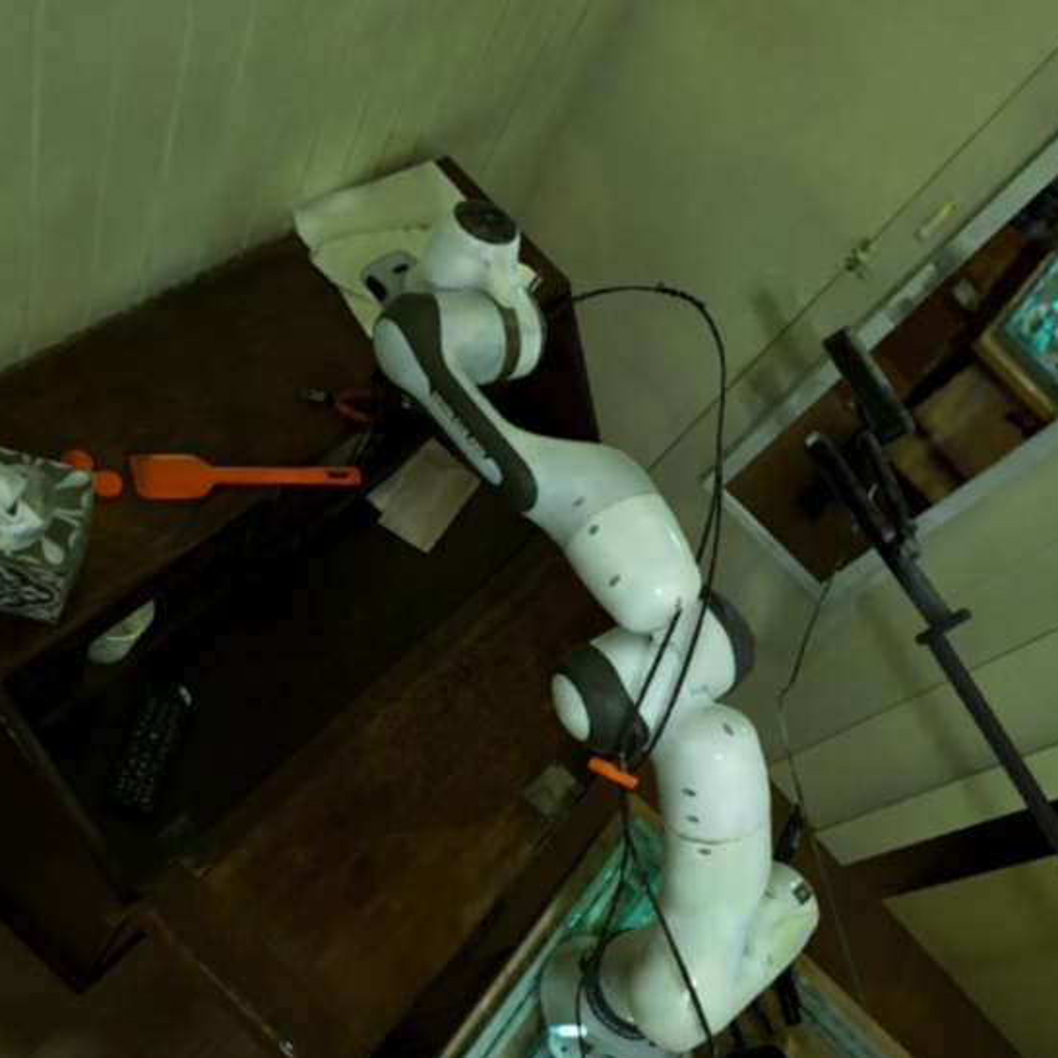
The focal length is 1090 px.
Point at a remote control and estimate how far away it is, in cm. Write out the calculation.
Position in the image: (146, 781)
Opposite edges: (127, 807), (171, 684)
Span in pixels = √((171 − 127)² + (807 − 684)²) = 131 px
Physical span ≈ 16.1 cm
Distance = focal length × physical span / span in pixels = 1090 × 16.1 / 131 = 134.0 cm
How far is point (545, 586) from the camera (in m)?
1.733
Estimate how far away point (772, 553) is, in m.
2.293
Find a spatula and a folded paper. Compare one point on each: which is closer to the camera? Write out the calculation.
Spatula: at (144, 467), depth ≈ 121.4 cm
Folded paper: at (421, 497), depth ≈ 168.5 cm
Depths: 121.4 < 168.5
Answer: spatula
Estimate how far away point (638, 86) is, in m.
1.913
